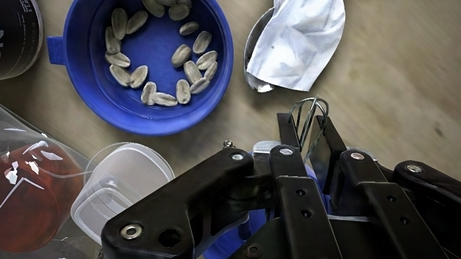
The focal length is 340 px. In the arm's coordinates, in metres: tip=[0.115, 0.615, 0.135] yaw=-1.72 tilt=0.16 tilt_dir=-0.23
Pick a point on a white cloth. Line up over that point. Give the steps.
White cloth: at (311, 24)
Where the gripper would land: (275, 93)
Gap right in the image ≈ 0.015 m
Gap up in the image ≈ 0.053 m
Image right, in the arm's axes = (cos(yaw), sin(yaw)) = (cos(-1.72), sin(-1.72)) = (-0.149, -0.989)
Image up, in the arm's axes = (-sin(yaw), cos(yaw)) = (0.989, -0.149)
Move = gap right * image right + gap up * image up = 0.015 * (-0.149, -0.989) + 0.053 * (0.989, -0.149) = (0.050, -0.023) m
New position = tip + move = (0.115, 0.615) + (0.050, -0.023) = (0.165, 0.592) m
Length of the move = sqrt(0.050^2 + (-0.023)^2) = 0.055 m
Lined up already (within 0.02 m)? 0.055 >= 0.02, so no
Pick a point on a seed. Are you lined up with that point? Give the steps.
Seed: at (119, 15)
Where the gripper would land: (275, 93)
Gap right in the image ≈ -0.119 m
Gap up in the image ≈ 0.051 m
Image right, in the arm's axes = (cos(yaw), sin(yaw)) = (cos(-1.72), sin(-1.72)) = (-0.149, -0.989)
Image up, in the arm's axes = (-sin(yaw), cos(yaw)) = (0.989, -0.149)
Move = gap right * image right + gap up * image up = -0.119 * (-0.149, -0.989) + 0.051 * (0.989, -0.149) = (0.068, 0.110) m
New position = tip + move = (0.115, 0.615) + (0.068, 0.110) = (0.183, 0.725) m
Length of the move = sqrt(0.068^2 + 0.110^2) = 0.129 m
Lined up (within 0.02 m)? 0.129 >= 0.02, so no
